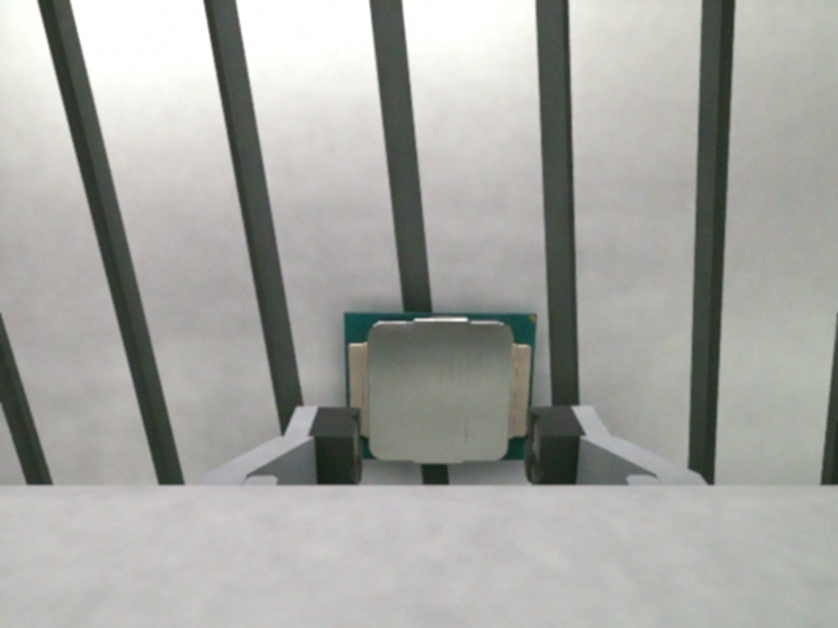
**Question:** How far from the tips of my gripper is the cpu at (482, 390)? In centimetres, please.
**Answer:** 3.0 centimetres

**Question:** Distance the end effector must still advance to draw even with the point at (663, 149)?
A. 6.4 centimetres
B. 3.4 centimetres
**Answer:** B

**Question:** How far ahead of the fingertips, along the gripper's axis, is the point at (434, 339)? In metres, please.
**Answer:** 0.027 metres

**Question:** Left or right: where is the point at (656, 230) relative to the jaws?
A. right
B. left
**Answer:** A

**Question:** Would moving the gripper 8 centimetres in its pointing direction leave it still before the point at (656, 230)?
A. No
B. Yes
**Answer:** A

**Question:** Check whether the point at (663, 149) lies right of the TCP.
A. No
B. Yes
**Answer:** B

